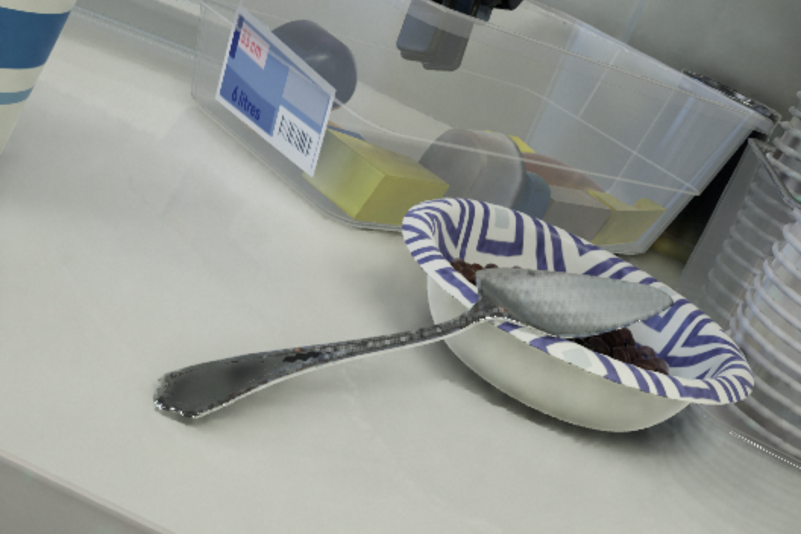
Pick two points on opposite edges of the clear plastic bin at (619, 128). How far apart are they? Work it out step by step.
Actual span: about 31.1 cm
Edge pixels: (200, 17), (683, 207)
Span in pixels = sqrt((683 - 200)^2 + (207 - 17)^2) = 519 px
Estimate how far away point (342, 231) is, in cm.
49.1
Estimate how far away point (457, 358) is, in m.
0.413
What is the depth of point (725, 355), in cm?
43.5
